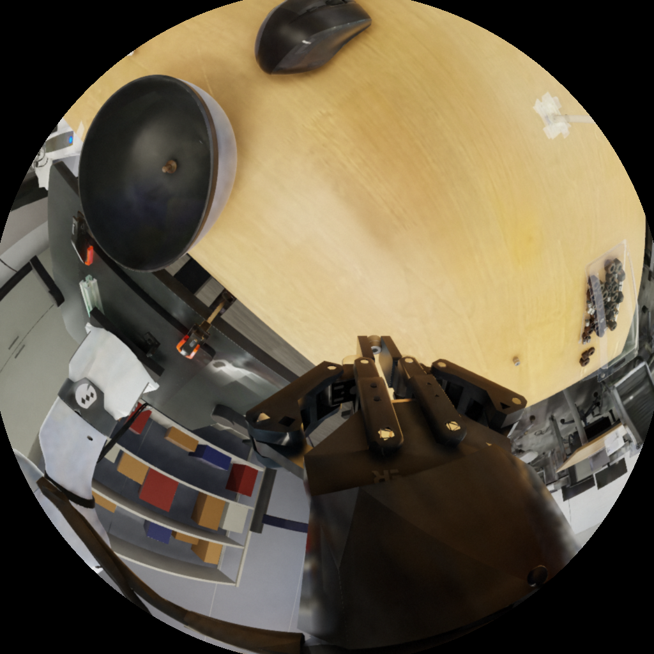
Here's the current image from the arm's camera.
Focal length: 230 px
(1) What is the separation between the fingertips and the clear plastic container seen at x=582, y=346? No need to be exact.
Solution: 42 cm
